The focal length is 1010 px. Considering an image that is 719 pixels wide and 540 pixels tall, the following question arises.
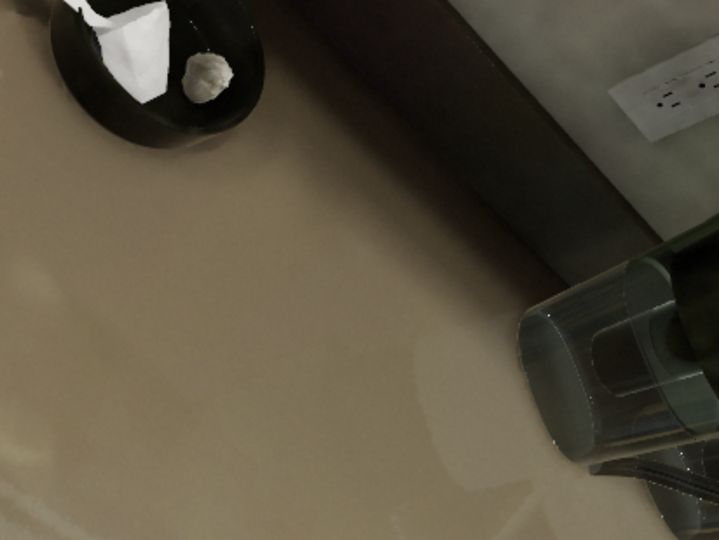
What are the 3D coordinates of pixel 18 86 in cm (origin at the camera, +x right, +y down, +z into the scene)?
(-20.5, -11.1, 61.2)

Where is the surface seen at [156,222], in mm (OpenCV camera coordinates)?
(-130, -31, 653)

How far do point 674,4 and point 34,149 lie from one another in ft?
1.524

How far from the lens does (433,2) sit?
777 mm

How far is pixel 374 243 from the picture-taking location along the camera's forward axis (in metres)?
0.795

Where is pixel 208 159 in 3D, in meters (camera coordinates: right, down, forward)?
(-0.104, -0.077, 0.700)

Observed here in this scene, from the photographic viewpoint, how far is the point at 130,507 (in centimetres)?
58.2

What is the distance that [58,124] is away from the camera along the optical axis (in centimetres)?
62.4

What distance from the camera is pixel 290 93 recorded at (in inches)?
30.71

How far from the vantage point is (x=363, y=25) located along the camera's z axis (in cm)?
81.1

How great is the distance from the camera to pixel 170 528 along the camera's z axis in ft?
1.956

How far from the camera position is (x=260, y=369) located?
67.8 cm

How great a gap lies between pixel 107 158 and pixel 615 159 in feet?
1.449

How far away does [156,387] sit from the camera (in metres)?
0.617

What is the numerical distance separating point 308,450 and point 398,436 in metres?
0.090
